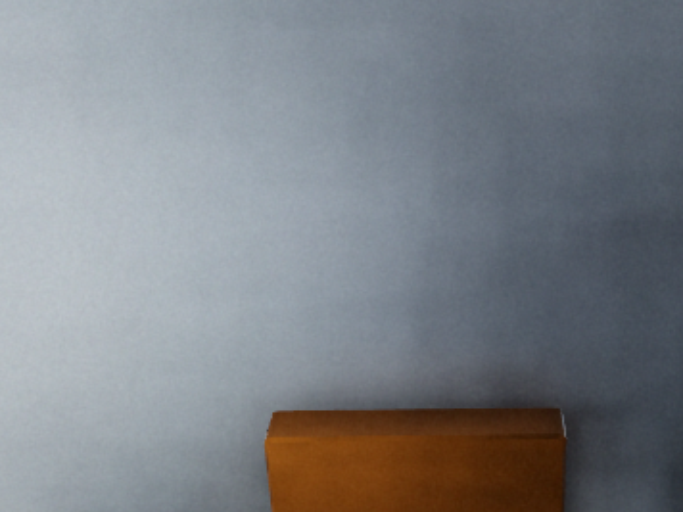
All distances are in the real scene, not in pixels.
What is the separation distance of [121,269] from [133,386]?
0.011 m

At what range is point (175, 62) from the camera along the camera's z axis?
9.0cm

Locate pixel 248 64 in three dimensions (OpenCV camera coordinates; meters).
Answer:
(-0.007, -0.015, 0.090)

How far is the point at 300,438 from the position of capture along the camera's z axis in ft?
0.322

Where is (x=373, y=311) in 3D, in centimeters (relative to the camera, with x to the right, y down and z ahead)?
(0.3, 0.5, 9.8)

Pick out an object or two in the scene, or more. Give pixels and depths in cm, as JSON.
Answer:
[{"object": "orange square tile", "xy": [367, 505], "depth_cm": 10.0}]

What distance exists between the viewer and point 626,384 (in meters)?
0.099

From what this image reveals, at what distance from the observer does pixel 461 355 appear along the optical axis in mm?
99

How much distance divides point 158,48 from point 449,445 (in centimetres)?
4.0

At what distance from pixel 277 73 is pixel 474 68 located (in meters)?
0.015

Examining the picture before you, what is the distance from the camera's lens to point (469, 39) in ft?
0.286

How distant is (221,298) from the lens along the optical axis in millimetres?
99

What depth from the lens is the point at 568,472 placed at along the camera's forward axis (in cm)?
10.3

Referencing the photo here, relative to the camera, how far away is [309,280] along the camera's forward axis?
3.82 inches
